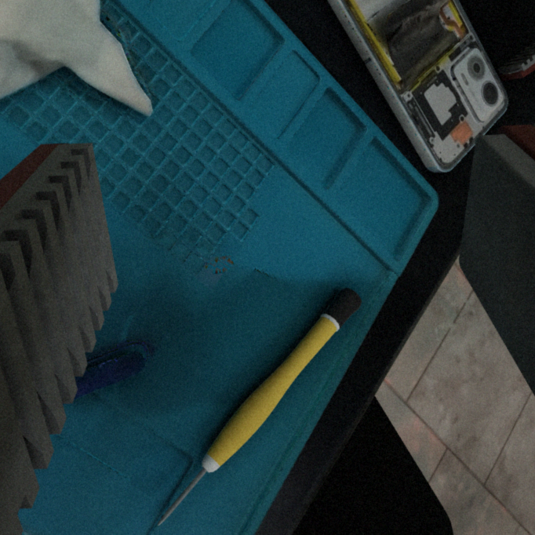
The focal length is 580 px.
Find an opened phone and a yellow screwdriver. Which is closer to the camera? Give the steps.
Opened phone: at (429, 92), depth ≈ 30.8 cm
Yellow screwdriver: at (282, 376), depth ≈ 25.2 cm
Comparison: 25.2 < 30.8
Closer to the camera: yellow screwdriver
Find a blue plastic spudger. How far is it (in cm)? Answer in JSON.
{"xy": [100, 374], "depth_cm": 21.9}
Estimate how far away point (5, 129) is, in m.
0.212
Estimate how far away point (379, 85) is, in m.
0.300
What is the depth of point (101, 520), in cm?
22.3
